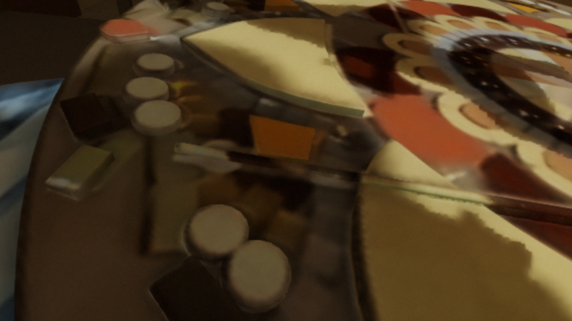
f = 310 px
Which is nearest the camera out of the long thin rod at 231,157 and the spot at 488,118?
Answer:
The long thin rod at 231,157 is the nearer one.
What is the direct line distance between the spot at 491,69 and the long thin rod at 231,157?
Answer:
About 170 millimeters.
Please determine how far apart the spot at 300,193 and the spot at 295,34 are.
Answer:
They're about 109 millimeters apart.
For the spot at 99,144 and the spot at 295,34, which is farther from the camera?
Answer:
The more distant is the spot at 295,34.
